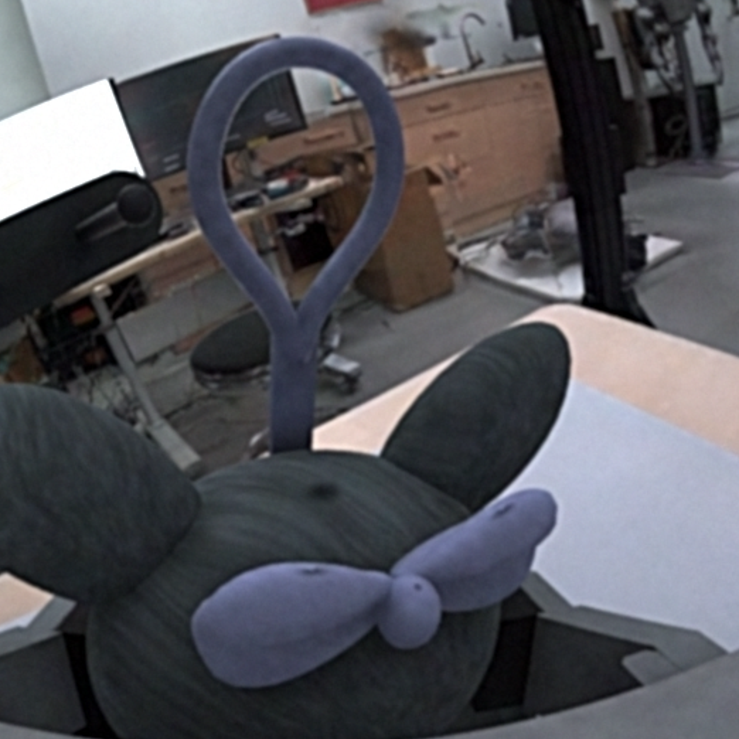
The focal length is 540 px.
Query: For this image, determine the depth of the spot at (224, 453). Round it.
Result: 1.6 meters
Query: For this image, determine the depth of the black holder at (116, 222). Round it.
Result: 0.1 meters
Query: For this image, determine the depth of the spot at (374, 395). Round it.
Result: 1.6 meters
